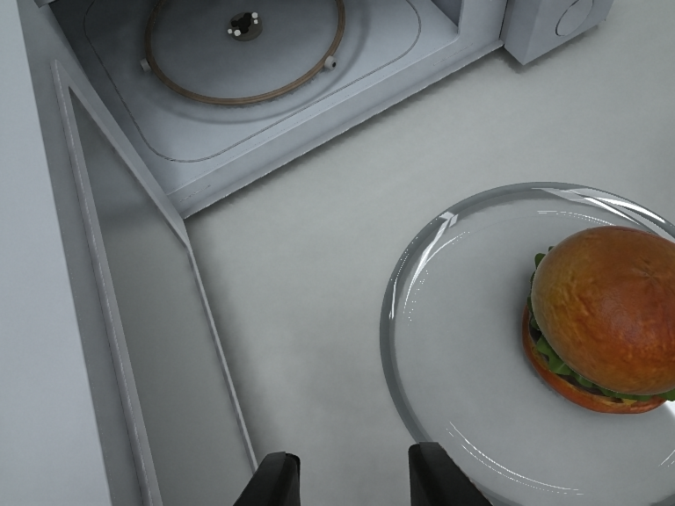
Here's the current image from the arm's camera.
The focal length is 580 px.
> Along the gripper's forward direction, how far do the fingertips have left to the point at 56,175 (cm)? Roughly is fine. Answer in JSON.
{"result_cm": 11}
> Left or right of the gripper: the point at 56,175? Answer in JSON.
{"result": "left"}
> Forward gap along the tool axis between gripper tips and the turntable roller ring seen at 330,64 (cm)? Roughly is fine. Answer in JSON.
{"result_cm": 40}
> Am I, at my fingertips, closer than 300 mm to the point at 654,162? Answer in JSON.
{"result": false}
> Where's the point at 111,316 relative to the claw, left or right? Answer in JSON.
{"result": "left"}
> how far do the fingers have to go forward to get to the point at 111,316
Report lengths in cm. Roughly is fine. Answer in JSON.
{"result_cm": 9}
